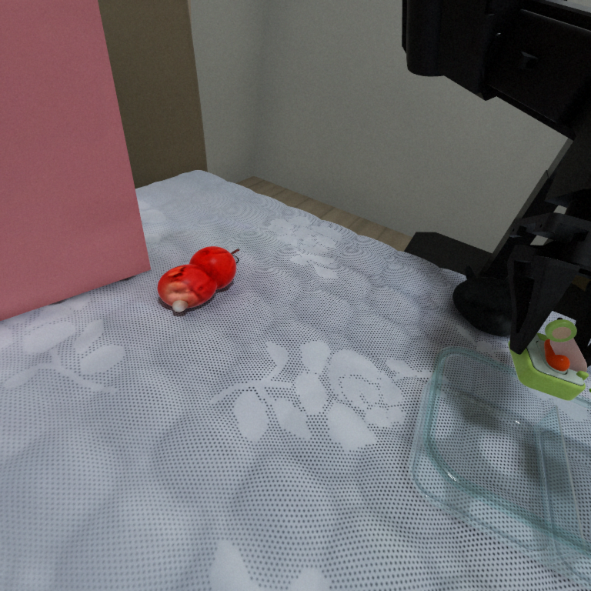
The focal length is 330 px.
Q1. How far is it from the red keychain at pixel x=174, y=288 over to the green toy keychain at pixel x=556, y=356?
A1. 0.337 m

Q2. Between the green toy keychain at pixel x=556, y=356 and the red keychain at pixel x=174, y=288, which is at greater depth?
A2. the red keychain

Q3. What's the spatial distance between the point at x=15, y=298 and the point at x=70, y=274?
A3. 0.050 m

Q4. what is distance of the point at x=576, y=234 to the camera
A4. 0.225 m

